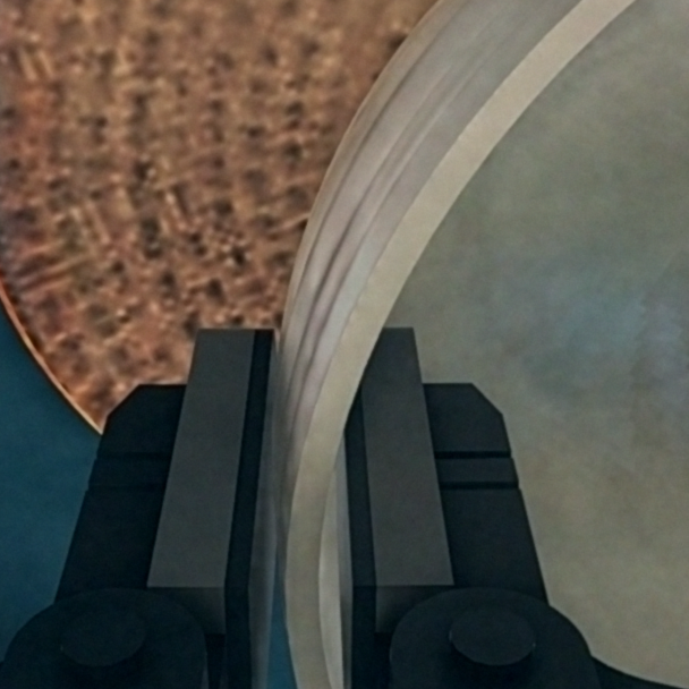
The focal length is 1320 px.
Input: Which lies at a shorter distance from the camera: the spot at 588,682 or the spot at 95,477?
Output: The spot at 588,682 is closer.
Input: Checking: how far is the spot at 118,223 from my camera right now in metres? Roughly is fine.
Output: The depth is 0.17 m.
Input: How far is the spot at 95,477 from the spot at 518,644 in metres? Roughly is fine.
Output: Around 0.04 m, point to point.
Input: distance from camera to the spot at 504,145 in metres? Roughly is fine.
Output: Looks like 0.15 m.
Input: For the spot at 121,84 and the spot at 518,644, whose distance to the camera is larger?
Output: The spot at 121,84 is deeper.
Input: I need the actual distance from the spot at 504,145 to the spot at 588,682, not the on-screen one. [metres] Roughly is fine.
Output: Approximately 0.08 m.
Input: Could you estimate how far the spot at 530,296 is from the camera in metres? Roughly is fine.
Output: I'd estimate 0.16 m.
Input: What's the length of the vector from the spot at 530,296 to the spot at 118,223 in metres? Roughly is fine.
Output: About 0.06 m apart.
